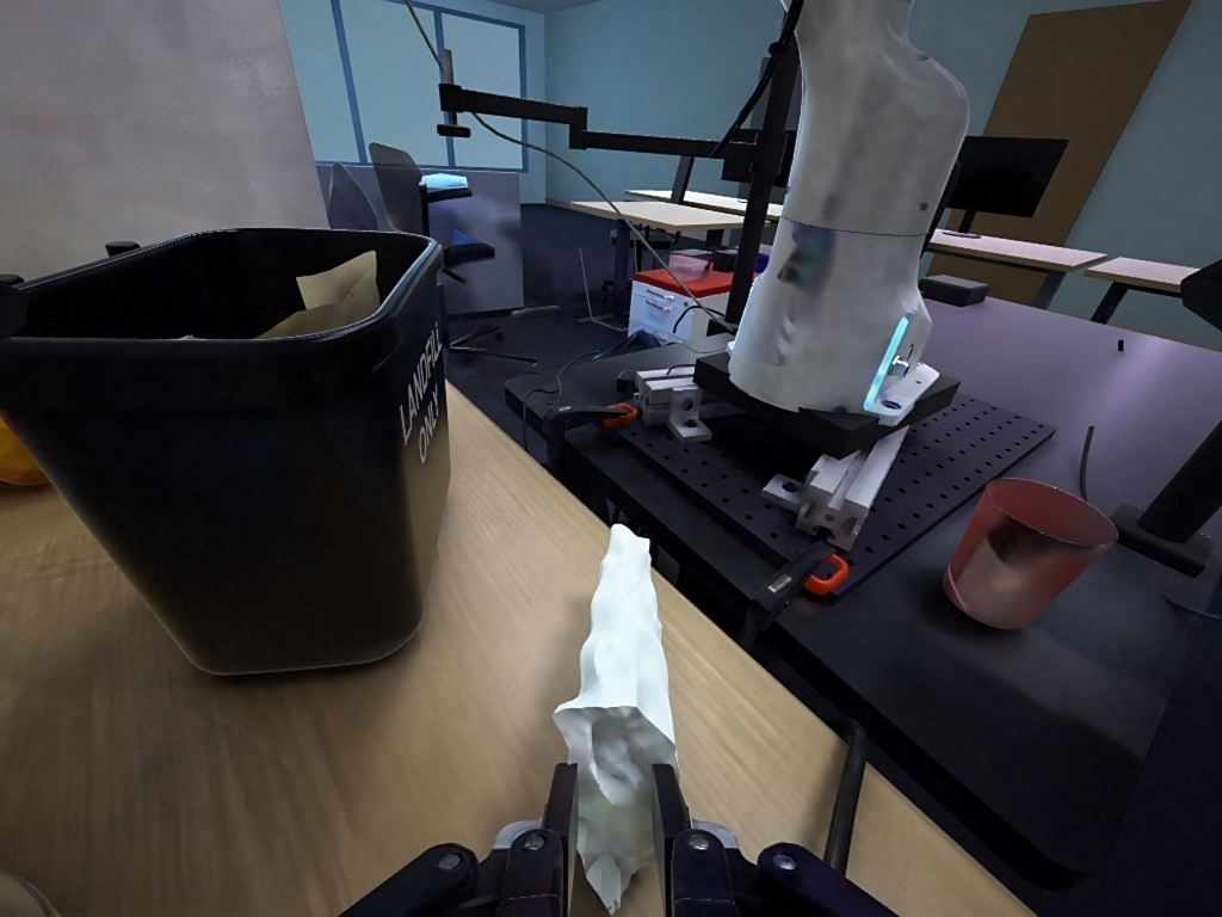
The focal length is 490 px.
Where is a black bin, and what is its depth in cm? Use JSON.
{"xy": [238, 542], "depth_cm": 17.5}
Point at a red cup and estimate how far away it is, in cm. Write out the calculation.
Position in the image: (1013, 566)
Opposite edges: (997, 627), (1062, 490)
Span in pixels = √((1062 − 997)² + (627 − 490)²) = 152 px
Physical span ≈ 10.1 cm
Distance = focal length × physical span ÷ span in pixels = 490 × 10.1 ÷ 152 = 32.6 cm
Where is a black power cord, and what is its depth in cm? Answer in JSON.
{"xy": [846, 787], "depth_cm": 18.2}
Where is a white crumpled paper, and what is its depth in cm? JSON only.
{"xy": [615, 808], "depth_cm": 15.7}
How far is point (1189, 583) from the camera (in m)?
0.383
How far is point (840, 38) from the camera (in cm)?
30.8
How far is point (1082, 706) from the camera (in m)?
0.289
